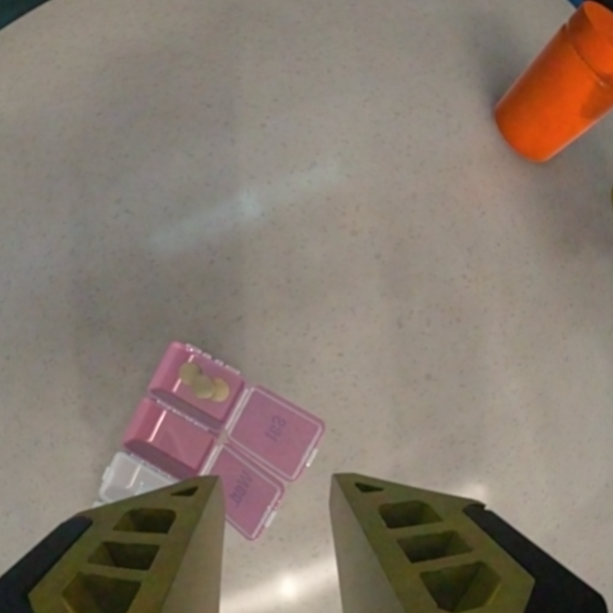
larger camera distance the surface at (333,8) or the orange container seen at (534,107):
the surface at (333,8)
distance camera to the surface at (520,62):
0.238 m
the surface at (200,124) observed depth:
0.203 m
